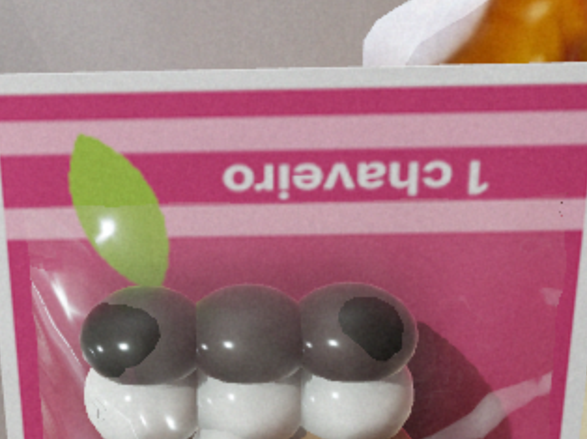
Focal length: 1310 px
Of the two, the point at (253, 64) and the pink keychain card at (344, 256), the one nearest the camera is the pink keychain card at (344, 256).
Going straight from the point at (253, 178) to the pink keychain card at (344, 256) covers 1.2 centimetres.
The camera sees the point at (137, 92) at a depth of 12.7 centimetres.
The point at (470, 73) lies at roughly 12.8 centimetres from the camera.
The camera depth at the point at (98, 88) is 12.7 centimetres.
